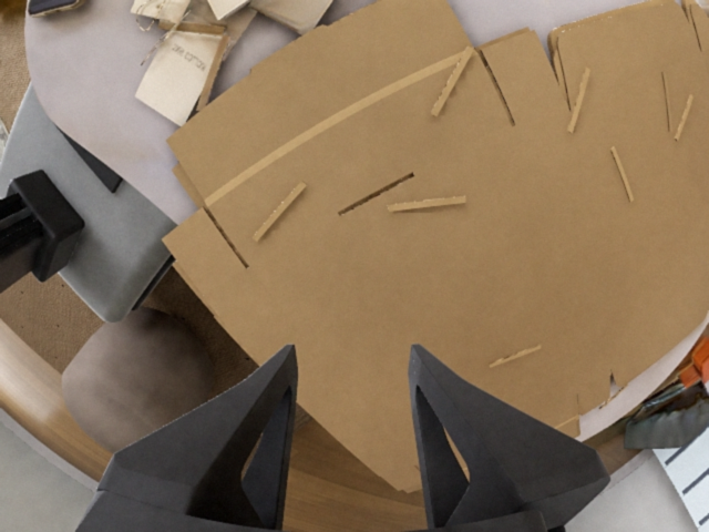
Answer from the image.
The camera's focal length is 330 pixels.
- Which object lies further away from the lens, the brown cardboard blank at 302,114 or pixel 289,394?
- The brown cardboard blank at 302,114
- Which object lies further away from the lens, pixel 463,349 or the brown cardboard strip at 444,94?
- Pixel 463,349
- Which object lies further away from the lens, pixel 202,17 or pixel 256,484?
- Pixel 202,17
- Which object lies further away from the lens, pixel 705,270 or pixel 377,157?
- Pixel 705,270
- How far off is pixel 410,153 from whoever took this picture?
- 19.3 cm
